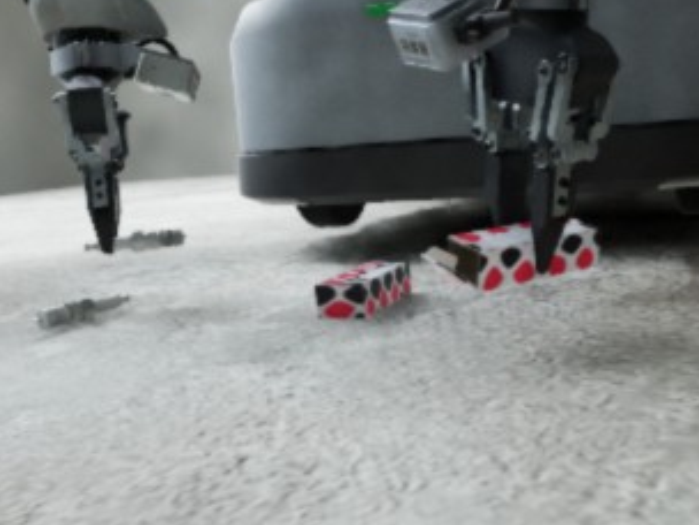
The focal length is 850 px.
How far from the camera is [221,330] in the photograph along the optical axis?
56.7 cm

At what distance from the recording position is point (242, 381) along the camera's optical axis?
0.44 m

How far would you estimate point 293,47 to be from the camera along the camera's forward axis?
30.50 inches

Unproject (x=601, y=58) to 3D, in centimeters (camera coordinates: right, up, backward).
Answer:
(11.9, 9.6, -38.6)

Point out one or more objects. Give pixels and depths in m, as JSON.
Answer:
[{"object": "small red dotted carton", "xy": [493, 247], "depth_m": 0.431}]

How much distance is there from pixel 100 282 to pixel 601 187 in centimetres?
47.1

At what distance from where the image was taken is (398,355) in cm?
45.9

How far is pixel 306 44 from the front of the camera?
30.18 inches

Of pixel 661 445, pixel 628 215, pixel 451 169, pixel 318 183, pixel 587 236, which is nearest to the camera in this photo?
pixel 661 445

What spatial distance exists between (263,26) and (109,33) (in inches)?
6.86

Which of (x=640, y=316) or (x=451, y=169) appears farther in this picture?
(x=451, y=169)

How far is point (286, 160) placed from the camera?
0.80 m

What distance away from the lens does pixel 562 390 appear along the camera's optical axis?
37.3 cm

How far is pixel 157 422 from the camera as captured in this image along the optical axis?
39.4 cm

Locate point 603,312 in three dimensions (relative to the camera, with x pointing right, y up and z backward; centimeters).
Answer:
(15.4, -3.0, -50.6)

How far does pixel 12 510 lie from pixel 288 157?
51.5cm

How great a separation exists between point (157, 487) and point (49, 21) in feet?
1.47

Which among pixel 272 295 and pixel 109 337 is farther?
pixel 272 295
